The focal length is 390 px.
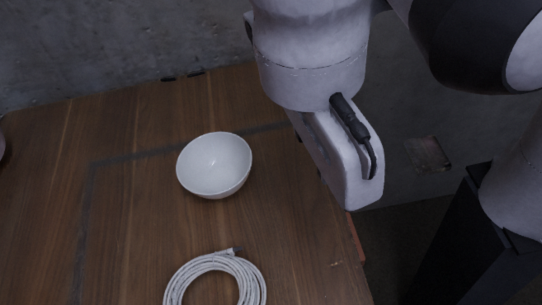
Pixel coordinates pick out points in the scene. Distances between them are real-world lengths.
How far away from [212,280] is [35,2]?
0.646 meters

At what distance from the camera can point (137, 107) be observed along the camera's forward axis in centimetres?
91.6

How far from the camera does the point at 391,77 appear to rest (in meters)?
1.076

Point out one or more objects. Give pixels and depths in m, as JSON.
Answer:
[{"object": "white bowl", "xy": [209, 161], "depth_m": 0.774}, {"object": "white ethernet cable", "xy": [174, 285], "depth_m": 0.619}]

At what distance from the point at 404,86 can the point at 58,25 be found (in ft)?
2.879

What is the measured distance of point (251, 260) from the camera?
657 millimetres

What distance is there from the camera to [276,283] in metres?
0.629

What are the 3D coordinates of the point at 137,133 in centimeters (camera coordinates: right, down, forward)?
(-29.7, -4.3, 86.7)

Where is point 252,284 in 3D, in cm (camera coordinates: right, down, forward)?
(-3.0, 20.8, 61.5)

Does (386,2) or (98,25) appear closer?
(386,2)

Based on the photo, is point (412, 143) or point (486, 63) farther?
point (412, 143)

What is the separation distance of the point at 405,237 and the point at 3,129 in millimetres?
1380

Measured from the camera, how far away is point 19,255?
716 millimetres

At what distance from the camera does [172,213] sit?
0.731 metres

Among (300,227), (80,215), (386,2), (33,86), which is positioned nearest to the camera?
(386,2)

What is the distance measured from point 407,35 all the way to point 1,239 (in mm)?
994

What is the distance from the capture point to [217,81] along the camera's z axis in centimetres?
93.8

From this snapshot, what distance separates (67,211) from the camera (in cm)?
76.2
